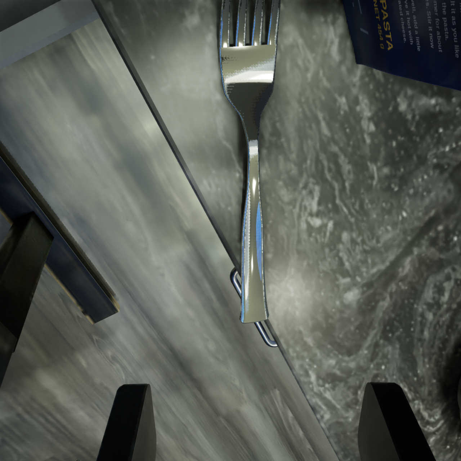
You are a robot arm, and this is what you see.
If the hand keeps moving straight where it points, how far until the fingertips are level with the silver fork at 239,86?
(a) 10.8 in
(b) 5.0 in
b
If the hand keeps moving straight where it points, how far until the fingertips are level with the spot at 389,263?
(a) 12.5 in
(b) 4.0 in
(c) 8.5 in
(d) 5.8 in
d
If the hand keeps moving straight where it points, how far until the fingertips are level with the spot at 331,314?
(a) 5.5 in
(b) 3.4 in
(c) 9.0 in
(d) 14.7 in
a
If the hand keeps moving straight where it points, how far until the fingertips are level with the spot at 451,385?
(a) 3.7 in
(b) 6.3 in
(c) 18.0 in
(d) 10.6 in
b
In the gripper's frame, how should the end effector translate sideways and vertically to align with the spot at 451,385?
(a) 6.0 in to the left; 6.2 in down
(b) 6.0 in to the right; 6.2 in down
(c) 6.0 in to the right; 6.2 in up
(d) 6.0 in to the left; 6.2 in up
b
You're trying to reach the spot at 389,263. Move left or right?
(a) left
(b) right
b
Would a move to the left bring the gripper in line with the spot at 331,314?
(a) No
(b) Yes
a
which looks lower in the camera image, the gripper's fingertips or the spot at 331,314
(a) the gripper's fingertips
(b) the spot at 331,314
a
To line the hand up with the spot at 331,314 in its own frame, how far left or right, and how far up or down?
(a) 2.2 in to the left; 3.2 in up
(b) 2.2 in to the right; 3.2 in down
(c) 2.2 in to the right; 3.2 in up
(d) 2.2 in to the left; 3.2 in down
b
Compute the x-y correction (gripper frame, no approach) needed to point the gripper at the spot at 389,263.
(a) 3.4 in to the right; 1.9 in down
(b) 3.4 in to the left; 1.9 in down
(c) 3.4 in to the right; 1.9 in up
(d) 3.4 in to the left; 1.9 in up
a
